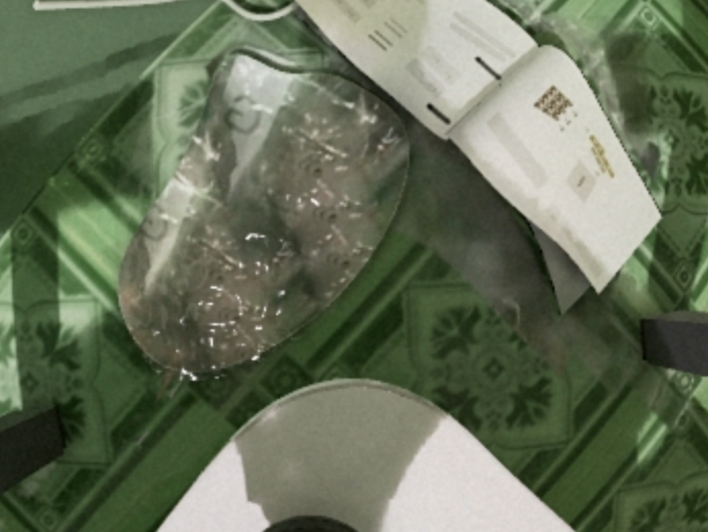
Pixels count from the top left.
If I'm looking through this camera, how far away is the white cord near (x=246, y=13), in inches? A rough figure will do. About 18 inches
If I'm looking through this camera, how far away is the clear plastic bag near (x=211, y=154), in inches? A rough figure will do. About 17 inches
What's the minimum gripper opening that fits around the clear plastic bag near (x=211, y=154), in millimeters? About 233 millimeters
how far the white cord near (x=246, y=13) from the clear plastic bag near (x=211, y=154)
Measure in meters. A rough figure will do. About 0.14 meters
